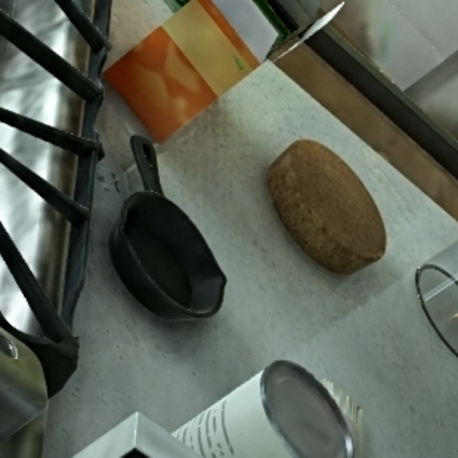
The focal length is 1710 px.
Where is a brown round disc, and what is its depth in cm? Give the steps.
Pixel: (325, 223)
Edge pixels: (286, 149), (365, 267)
Size in pixels = sqrt((365 - 286)^2 + (267 - 149)^2) = 142 px
True size: about 11.1 cm
Distance from the camera = focal length * true size / size in pixels = 1710 * 11.1 / 142 = 133.7 cm
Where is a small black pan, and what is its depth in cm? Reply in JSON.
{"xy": [163, 277], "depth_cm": 112.9}
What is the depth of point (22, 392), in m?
0.844
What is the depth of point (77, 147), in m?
1.064
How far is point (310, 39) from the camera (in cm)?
176.4
